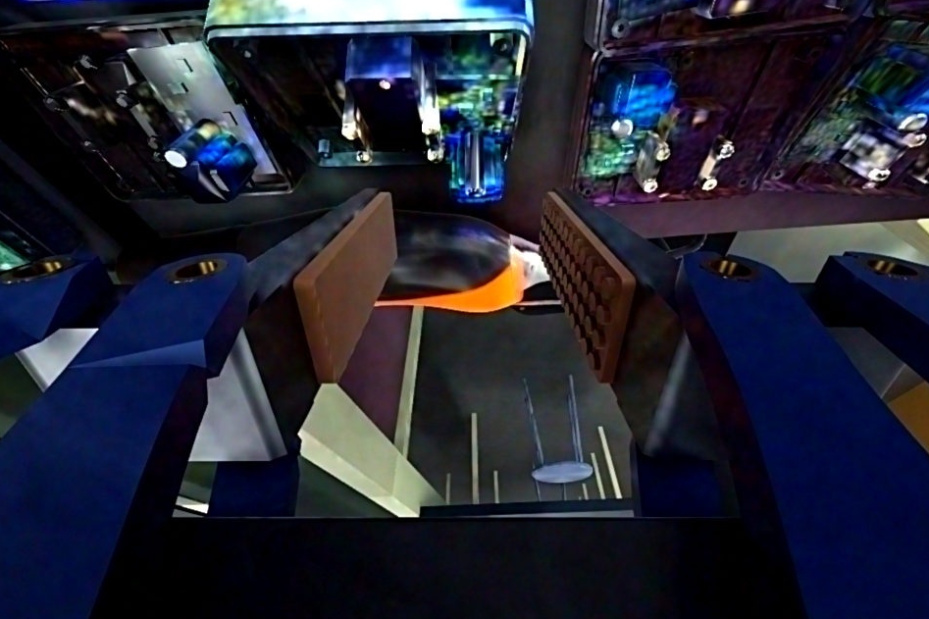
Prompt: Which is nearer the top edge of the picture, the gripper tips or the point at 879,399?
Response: the gripper tips

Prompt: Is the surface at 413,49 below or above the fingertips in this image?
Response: above

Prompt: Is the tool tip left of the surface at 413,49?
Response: no

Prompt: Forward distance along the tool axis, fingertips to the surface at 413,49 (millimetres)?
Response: 23 mm

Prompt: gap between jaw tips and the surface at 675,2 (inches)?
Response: 4.3 in

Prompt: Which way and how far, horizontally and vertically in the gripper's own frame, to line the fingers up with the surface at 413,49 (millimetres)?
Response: 16 mm to the left, 47 mm up

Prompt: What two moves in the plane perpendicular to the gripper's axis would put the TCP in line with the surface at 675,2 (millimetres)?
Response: 72 mm to the right, 64 mm up

